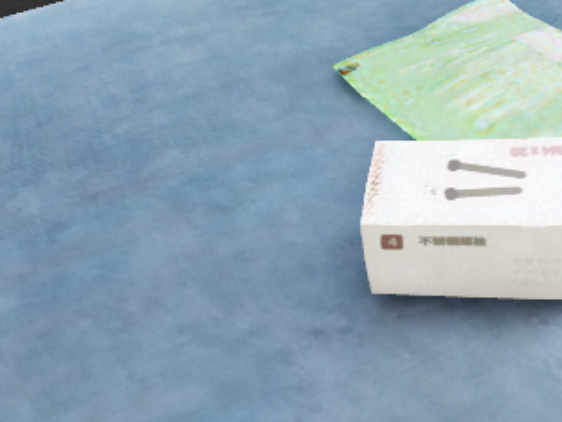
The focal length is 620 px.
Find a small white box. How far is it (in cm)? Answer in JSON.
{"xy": [472, 224], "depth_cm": 15.7}
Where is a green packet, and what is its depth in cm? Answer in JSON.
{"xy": [521, 78], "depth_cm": 23.7}
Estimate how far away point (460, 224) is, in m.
0.16
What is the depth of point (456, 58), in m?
0.26
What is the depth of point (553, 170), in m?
0.17
